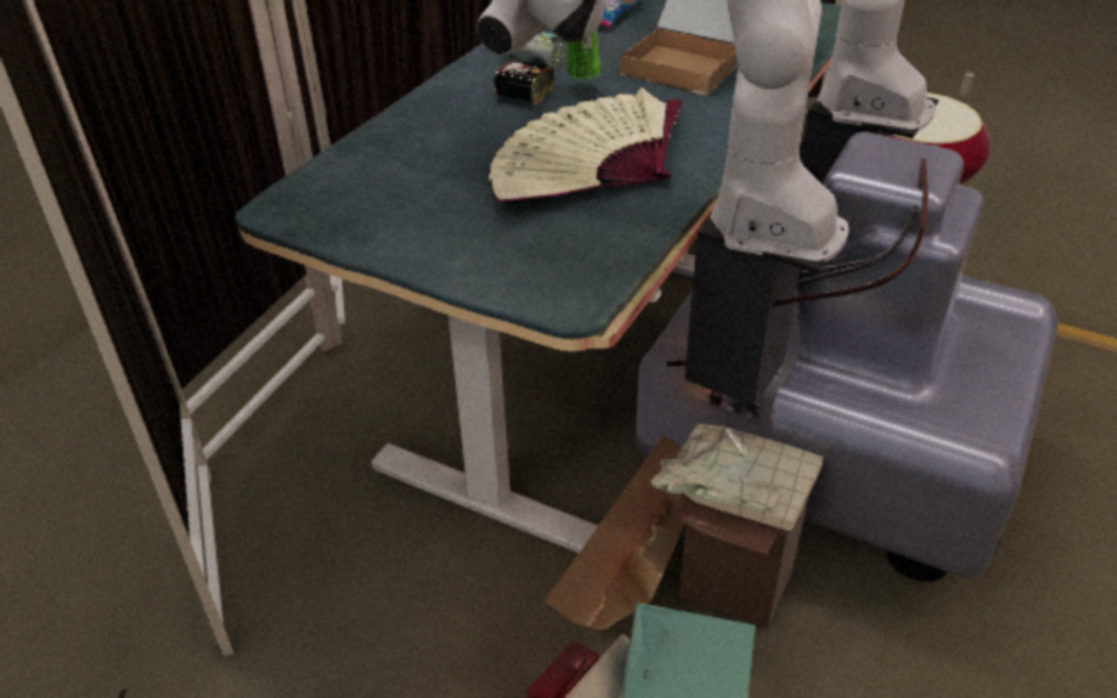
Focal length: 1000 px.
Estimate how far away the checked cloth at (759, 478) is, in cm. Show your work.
Physical span: about 24.3 cm
Endpoints: (679, 452), (807, 495)
Apparent span = sqrt((807 - 679)^2 + (495 - 452)^2) = 135 px
Depth = focal length * physical span / apparent span = 1000 * 24.3 / 135 = 180.0 cm
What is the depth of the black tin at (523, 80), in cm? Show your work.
Physical span: about 12.8 cm
Endpoints: (493, 75), (553, 86)
Apparent span = sqrt((553 - 493)^2 + (86 - 75)^2) = 61 px
Depth = focal length * physical span / apparent span = 1000 * 12.8 / 61 = 209.8 cm
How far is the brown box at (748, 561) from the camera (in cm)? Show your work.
Physical span: about 21.4 cm
Endpoints: (682, 563), (793, 561)
Apparent span = sqrt((793 - 682)^2 + (563 - 561)^2) = 111 px
Depth = focal length * physical span / apparent span = 1000 * 21.4 / 111 = 192.8 cm
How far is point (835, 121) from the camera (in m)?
1.965
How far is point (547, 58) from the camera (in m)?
2.113
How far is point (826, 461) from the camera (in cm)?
184.0
